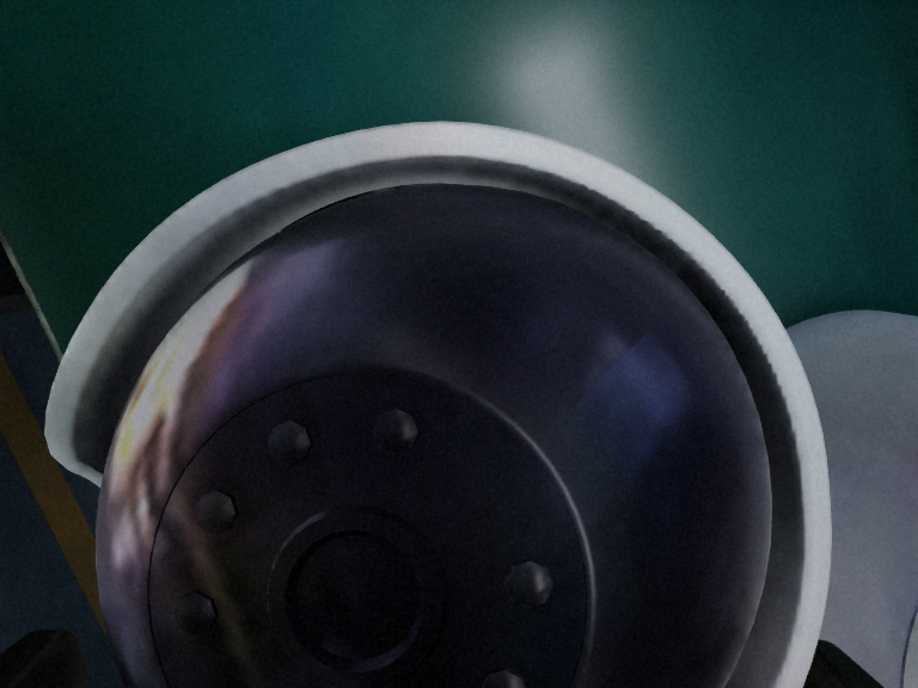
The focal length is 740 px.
Sideways adjustment for the spot at pixel x=43, y=281? [millimetres]

101 mm to the left

fingertips—the spot at pixel x=257, y=23 distance? [millimetres]

154 mm

What's the distance from my viewpoint to the spot at pixel x=43, y=281? [millimetres]

188 mm

From the gripper's perspective, how far above or below its aim is the spot at pixel x=43, y=281? [millimetres]

4 mm up

How far ahead of the fingertips is the spot at pixel x=444, y=131, measured along the gripper's pointing direction? [millimetres]

7 mm

Move the jaws to point at the spot at pixel x=444, y=131: how far each way? [millimetres]

2 mm to the right, 68 mm up

